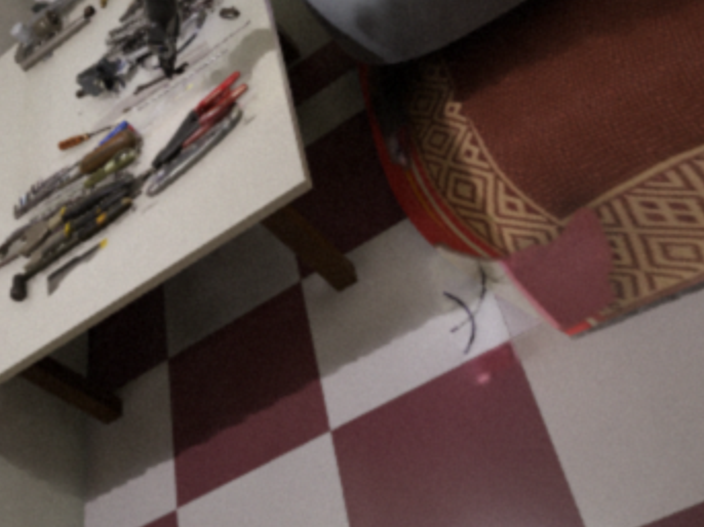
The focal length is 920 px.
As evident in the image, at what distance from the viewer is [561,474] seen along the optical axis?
1.17 m

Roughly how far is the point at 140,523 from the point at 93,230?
0.51 meters

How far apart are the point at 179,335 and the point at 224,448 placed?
0.978 feet

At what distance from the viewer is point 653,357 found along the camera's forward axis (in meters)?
1.18

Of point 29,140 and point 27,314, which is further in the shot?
point 29,140

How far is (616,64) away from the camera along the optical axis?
1.44 m

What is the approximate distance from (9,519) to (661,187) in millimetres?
1108

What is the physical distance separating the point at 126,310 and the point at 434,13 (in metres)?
0.85

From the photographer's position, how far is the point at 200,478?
149.8 cm

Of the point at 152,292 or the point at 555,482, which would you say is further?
the point at 152,292

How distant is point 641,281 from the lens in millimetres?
1234

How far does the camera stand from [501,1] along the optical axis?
1.50 meters

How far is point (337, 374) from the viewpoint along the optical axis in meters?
1.45

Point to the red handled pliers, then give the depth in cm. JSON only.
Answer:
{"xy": [187, 130], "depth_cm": 136.5}

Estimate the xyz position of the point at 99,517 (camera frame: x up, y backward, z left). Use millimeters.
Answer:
(-448, -1581, 443)

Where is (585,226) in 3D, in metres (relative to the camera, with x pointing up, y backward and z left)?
(0.051, -1.318, -0.322)

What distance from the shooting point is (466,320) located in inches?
53.71

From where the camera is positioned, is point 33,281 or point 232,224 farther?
point 33,281
